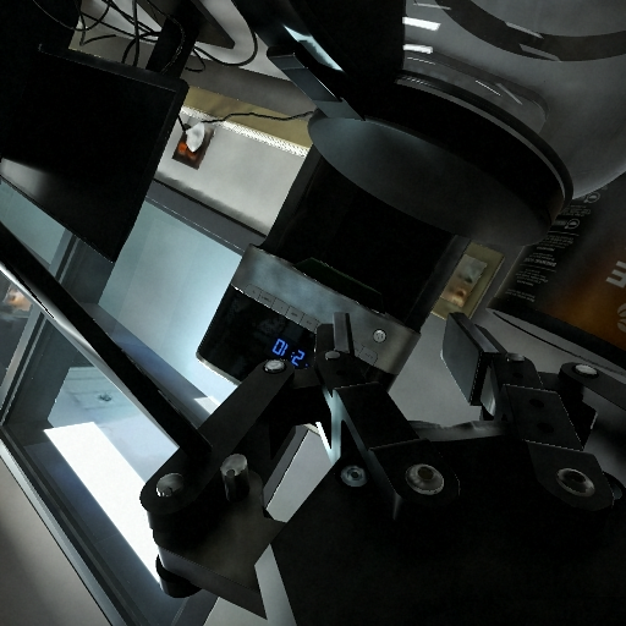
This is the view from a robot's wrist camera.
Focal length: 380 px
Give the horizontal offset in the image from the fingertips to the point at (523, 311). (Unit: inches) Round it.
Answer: right 7
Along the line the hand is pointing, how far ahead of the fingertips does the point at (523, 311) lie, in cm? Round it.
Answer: 21
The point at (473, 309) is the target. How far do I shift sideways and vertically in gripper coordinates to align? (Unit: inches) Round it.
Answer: right 7, down 6
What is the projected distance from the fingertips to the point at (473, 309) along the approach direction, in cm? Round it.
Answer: 37
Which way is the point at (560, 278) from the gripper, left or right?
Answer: right
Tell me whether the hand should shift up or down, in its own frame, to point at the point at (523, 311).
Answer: down
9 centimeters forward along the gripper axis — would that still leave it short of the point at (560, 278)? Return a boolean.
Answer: True
